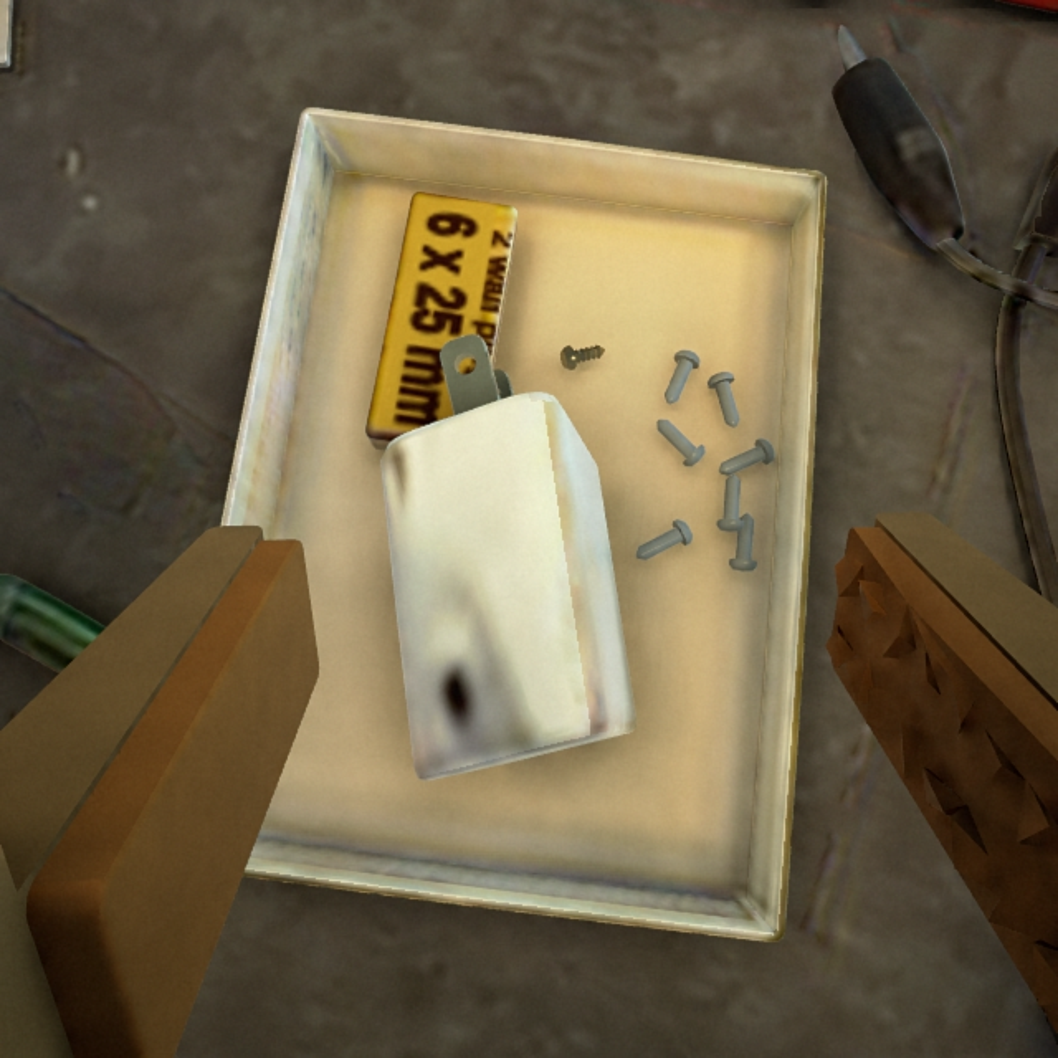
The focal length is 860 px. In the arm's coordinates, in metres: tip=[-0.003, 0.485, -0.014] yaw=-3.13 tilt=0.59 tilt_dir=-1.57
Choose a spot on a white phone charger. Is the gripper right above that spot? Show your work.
White phone charger: at (559, 671)
Spot straight below the gripper: (556, 623)
Gap right in the picture ≈ 0.001 m
Gap up in the picture ≈ -0.005 m
Picture right, in the arm's axes = (cos(yaw), sin(yaw)) = (cos(-3.13), sin(-3.13)) = (-1.000, -0.012)
Picture up, in the arm's axes = (-sin(yaw), cos(yaw)) = (0.012, -1.000)
Move = gap right * picture right + gap up * picture up = 0.001 * (-1.000, -0.012) + (-0.005) * (0.012, -1.000) = (-0.001, 0.005) m
New position = tip + move = (-0.003, 0.485) + (-0.001, 0.005) = (-0.004, 0.490) m
Length of the move = sqrt((-0.001)^2 + 0.005^2) = 0.005 m
Lined up (within 0.02 m)? 0.005 < 0.02, so yes
